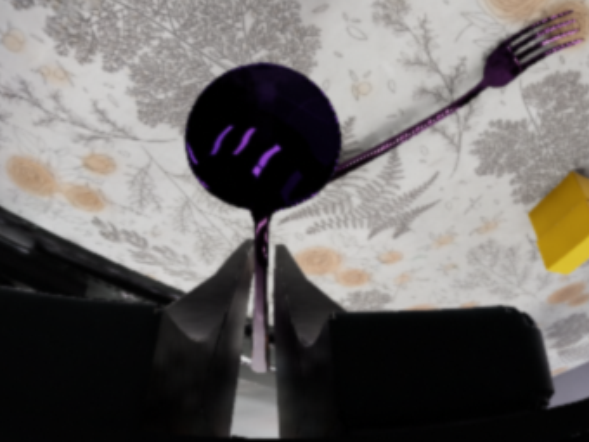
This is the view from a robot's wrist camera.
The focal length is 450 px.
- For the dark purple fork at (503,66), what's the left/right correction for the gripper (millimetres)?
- Laterally, the dark purple fork at (503,66) lies away from the gripper tips by 118 millimetres right.
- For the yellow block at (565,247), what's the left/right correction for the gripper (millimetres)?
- Laterally, the yellow block at (565,247) lies away from the gripper tips by 196 millimetres right.
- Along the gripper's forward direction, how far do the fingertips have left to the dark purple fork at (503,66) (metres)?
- In the pointing direction, the distance still to close between the jaws and the dark purple fork at (503,66) is 0.097 metres.
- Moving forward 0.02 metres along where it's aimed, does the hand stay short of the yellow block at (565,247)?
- Yes.
